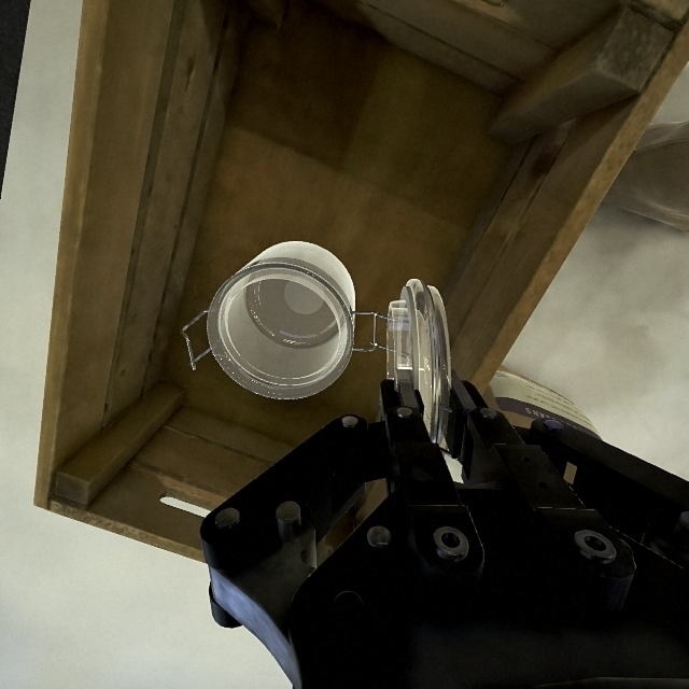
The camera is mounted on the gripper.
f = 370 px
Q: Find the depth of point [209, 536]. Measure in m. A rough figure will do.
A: 0.08 m
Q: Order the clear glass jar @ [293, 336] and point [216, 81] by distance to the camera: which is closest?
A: Point [216, 81]
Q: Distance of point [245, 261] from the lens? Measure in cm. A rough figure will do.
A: 30 cm
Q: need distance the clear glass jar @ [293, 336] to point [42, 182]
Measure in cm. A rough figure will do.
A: 23 cm
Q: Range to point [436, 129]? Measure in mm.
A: 262 mm
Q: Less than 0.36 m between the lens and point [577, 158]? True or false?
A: True
